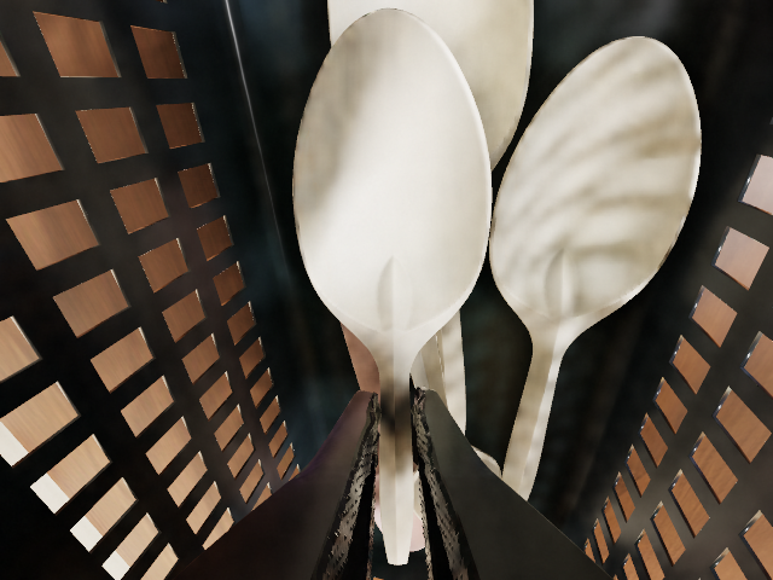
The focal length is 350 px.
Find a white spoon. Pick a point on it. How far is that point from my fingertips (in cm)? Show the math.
Where the fingertips would meet: pixel (394, 408), depth ≈ 9.7 cm
White spoon: pixel (633, 143), depth ≈ 6.8 cm
Forward = object depth - fingertip depth = 6.8 - 9.7 = -2.9 cm
Right of the fingertips ≈ 4.5 cm
Down from the fingertips ≈ -6.1 cm
Distance = √(forward² + right² + down²) = √((-2.9)² + 4.5² + (-6.1)²) = 8.1 cm
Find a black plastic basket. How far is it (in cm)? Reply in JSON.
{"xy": [304, 352], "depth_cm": 12.7}
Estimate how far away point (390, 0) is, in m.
0.07
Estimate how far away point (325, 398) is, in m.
0.14
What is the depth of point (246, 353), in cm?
14.0
